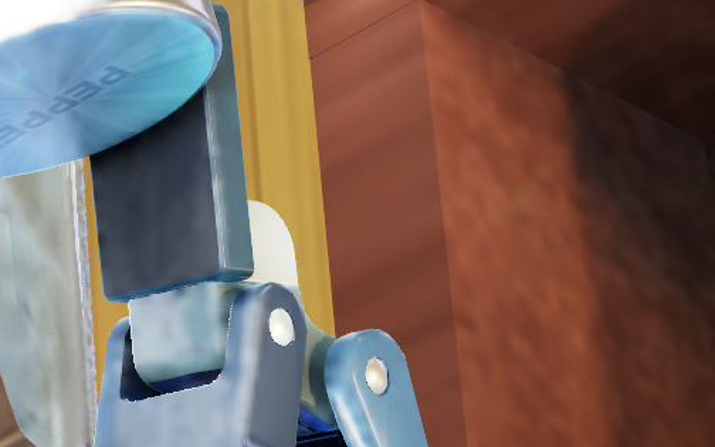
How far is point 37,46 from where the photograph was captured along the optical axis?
440 mm

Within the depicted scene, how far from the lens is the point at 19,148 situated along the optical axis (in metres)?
0.466

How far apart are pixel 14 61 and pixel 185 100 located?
3.4 centimetres

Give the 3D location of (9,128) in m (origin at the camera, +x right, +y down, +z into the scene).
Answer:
(-0.044, -0.012, 0.459)

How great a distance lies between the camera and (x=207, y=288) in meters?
0.470

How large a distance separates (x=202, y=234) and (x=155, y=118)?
1.6 cm

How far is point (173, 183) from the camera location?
473mm

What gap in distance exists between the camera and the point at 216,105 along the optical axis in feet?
1.546

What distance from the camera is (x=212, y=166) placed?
469mm

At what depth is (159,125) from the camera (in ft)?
1.558

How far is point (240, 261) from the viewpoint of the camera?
470mm

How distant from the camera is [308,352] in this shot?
48.1 centimetres

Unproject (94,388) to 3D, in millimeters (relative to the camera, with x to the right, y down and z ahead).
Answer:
(-66, 41, 911)

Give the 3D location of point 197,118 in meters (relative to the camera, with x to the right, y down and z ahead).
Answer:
(-0.021, -0.014, 0.471)
